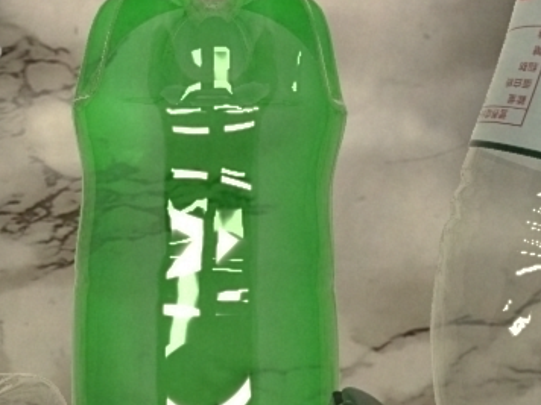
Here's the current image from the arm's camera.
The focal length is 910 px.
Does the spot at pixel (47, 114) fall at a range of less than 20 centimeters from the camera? no
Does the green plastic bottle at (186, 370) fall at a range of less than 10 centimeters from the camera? no
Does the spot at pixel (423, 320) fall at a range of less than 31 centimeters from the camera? yes
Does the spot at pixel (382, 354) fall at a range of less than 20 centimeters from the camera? no
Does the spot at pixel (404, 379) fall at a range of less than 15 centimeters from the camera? no
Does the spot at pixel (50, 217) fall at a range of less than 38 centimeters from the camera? yes
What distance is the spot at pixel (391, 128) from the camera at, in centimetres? Maybe 24.3 centimeters.
